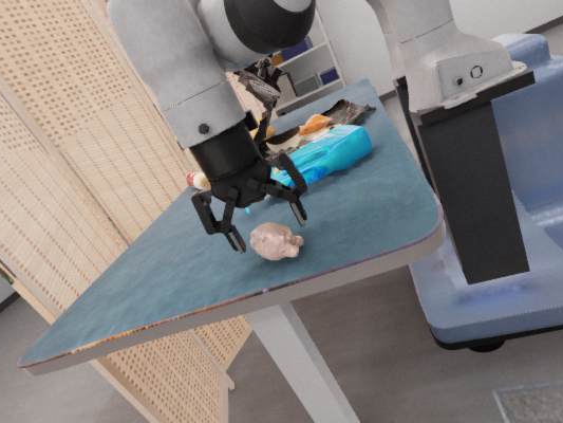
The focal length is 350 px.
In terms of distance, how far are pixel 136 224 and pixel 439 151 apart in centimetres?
97.0

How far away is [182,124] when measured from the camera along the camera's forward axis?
0.396 meters

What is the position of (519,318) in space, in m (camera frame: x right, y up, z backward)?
(0.608, -0.274, -0.879)

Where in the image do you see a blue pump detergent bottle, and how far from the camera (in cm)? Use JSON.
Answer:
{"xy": [355, 142], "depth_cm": 66.3}

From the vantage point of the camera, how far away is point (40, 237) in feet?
2.685

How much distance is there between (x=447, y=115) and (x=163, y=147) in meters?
1.024

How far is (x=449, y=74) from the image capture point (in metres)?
0.665

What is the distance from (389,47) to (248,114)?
864 mm

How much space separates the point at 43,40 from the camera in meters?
1.081

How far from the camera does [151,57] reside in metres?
0.367

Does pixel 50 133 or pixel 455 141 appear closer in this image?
pixel 455 141

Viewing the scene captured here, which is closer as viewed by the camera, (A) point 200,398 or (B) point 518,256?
(B) point 518,256

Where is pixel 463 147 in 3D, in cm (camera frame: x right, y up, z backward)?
(37.7, 13.3, -71.8)

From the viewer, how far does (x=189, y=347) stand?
4.034 ft

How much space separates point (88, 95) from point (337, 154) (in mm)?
919

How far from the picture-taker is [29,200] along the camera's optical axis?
2.775 ft

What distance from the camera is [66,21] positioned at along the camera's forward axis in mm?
1141

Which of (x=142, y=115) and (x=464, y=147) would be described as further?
(x=142, y=115)
